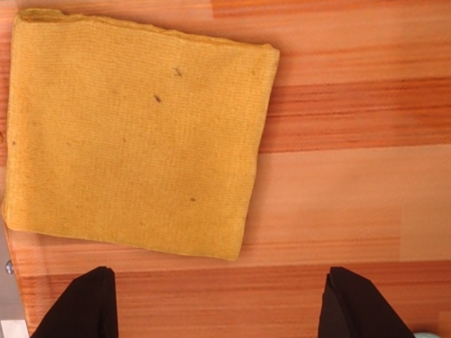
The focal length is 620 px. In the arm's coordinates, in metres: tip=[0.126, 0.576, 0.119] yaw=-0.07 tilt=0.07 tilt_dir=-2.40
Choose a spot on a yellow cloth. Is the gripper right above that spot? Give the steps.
Yellow cloth: pixel (93, 125)
Where the gripper would land: (218, 148)
Offset right in the picture ≈ -0.051 m
Offset up in the picture ≈ 0.009 m
Picture right, in the arm's axes = (cos(yaw), sin(yaw)) = (cos(-0.07), sin(-0.07)) = (0.998, -0.070)
Picture up, in the arm's axes = (-sin(yaw), cos(yaw)) = (0.070, 0.998)
Move = offset right × picture right + offset up × picture up = -0.051 × (0.998, -0.070) + 0.009 × (0.070, 0.998) = (-0.050, 0.013) m
Goal = tip + move = (0.126, 0.576) + (-0.050, 0.013) = (0.076, 0.589) m
Distance to move = √((-0.050)² + 0.013²) = 0.052 m
Lined up (within 0.02 m)? 0.052 ≥ 0.02, so no
